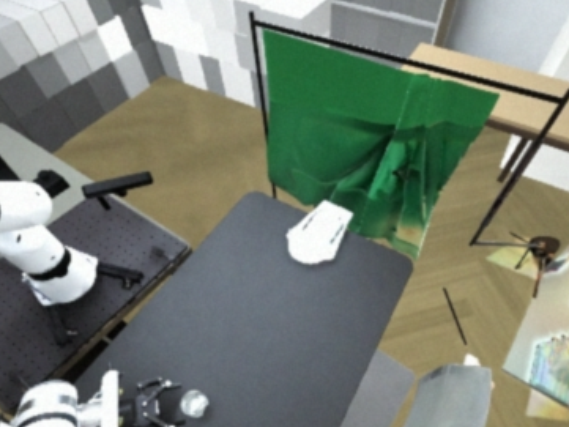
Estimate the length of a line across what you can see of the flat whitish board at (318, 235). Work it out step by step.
Real span ≈ 16.6 cm
Endpoints: (296, 225), (338, 244)
Span in the image = √((338 - 296)² + (244 - 225)²) = 46 px
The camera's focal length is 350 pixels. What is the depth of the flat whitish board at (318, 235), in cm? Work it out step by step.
Distance = focal length × real span / span in the image = 350 × 16.6 / 46 = 126.3 cm
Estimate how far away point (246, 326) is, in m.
1.064
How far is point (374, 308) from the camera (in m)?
1.103
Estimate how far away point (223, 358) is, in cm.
101.1
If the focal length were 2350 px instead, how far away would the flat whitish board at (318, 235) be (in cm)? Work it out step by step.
Distance = focal length × real span / span in the image = 2350 × 16.6 / 46 = 848.0 cm
